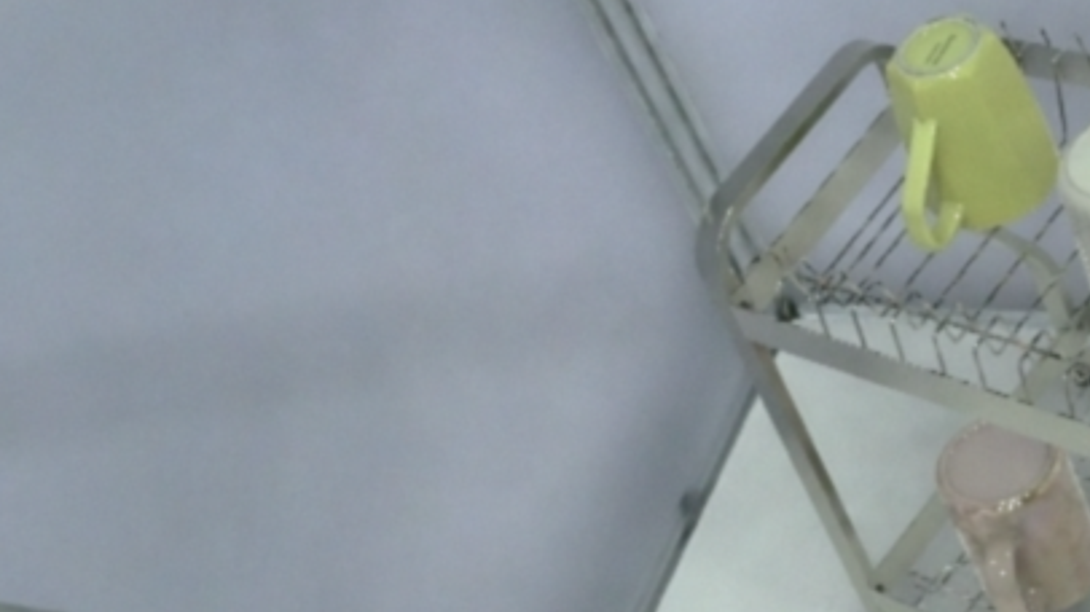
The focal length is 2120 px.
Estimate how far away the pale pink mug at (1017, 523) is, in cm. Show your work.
Physical span ~ 8.6 cm
Endpoints: (963, 549), (1082, 493)
Apparent span = sqrt((1082 - 963)**2 + (549 - 493)**2) = 132 px
Distance = focal length * physical span / apparent span = 2120 * 8.6 / 132 = 138.1 cm
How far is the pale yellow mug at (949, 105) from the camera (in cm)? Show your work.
Physical span ~ 12.8 cm
Endpoints: (918, 26), (996, 225)
Apparent span = sqrt((996 - 918)**2 + (225 - 26)**2) = 214 px
Distance = focal length * physical span / apparent span = 2120 * 12.8 / 214 = 126.8 cm
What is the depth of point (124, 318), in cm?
128.4
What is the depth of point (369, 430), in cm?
147.5
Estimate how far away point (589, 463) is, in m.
1.697
